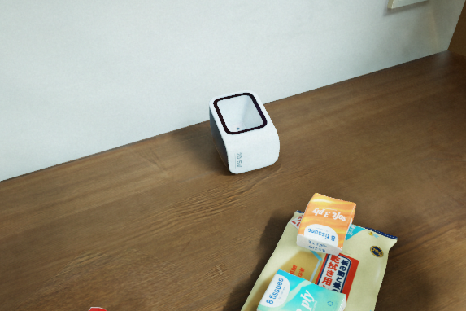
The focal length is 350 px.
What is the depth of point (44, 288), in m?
0.438
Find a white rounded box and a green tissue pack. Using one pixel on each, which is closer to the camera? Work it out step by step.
White rounded box: at (242, 124), depth ≈ 61.3 cm
Green tissue pack: at (307, 308), depth ≈ 33.2 cm
Compare the depths: 33.2 < 61.3
Closer: green tissue pack
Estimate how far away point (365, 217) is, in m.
0.483
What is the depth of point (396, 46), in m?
0.808
